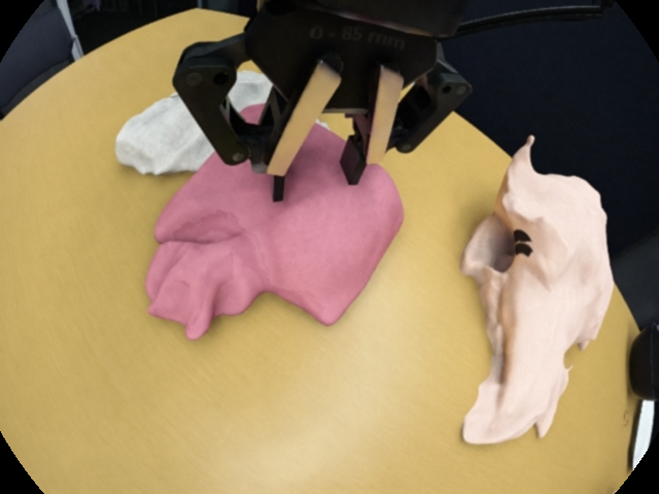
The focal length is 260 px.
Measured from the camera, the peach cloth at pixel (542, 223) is 15.6 cm away.
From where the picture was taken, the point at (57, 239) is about 16.5 cm away.
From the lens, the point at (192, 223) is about 18.4 cm away.
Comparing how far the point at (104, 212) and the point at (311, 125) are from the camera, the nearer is the point at (311, 125).
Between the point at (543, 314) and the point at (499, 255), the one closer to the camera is the point at (543, 314).
